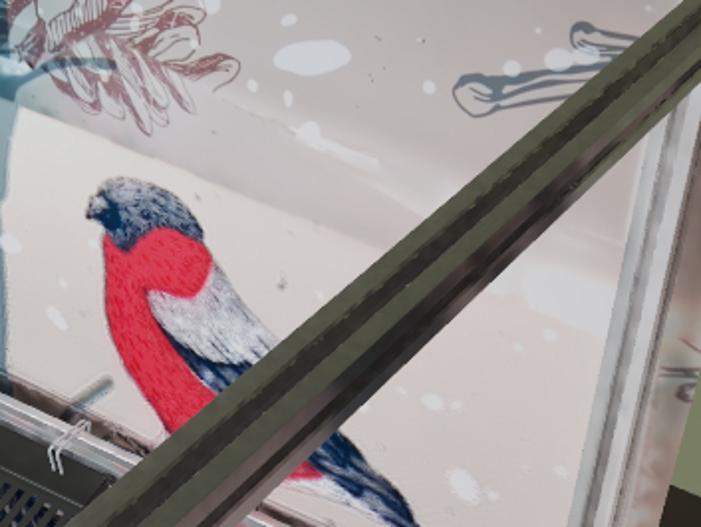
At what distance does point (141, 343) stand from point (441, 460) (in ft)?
0.935

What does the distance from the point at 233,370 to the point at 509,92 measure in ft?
1.243

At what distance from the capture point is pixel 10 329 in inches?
64.83

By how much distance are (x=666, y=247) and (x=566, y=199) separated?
328 millimetres

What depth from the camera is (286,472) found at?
2.251 ft

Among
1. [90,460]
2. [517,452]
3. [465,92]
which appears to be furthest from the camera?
[90,460]

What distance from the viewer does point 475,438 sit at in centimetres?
143.0

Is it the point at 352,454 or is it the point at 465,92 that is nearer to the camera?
the point at 465,92

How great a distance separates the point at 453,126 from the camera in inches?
51.29

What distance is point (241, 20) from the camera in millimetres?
1352

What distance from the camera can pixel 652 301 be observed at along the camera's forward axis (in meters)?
1.215

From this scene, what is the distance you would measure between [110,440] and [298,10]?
1.604 feet

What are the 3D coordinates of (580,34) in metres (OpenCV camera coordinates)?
(0.151, -0.150, 1.221)

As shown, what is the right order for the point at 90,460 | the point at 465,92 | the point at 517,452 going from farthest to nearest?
the point at 90,460, the point at 517,452, the point at 465,92

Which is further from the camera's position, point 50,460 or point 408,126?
point 50,460

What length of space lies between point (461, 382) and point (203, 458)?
764 millimetres

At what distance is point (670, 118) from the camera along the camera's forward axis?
1152 mm

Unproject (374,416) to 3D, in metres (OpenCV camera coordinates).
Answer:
(0.019, 0.122, 1.464)

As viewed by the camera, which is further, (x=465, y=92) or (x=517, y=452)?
(x=517, y=452)

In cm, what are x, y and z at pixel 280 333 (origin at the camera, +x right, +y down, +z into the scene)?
(-5.6, 5.6, 147.2)

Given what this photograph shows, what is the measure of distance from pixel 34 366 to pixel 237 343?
0.810 feet

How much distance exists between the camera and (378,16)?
1.292 meters

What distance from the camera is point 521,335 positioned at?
136.1cm
